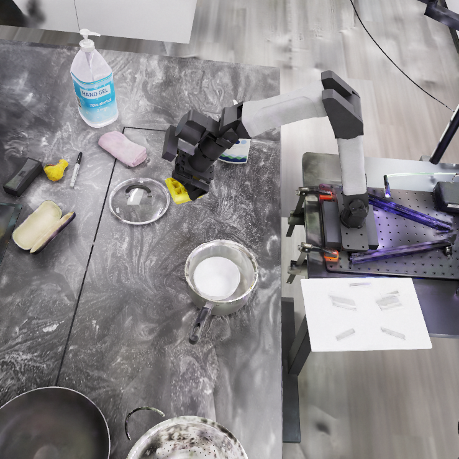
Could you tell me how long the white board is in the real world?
0.30 metres
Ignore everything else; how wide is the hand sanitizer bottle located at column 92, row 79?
0.12 metres
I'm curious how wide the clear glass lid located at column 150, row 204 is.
0.17 metres
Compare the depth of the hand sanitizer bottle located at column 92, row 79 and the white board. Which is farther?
The hand sanitizer bottle
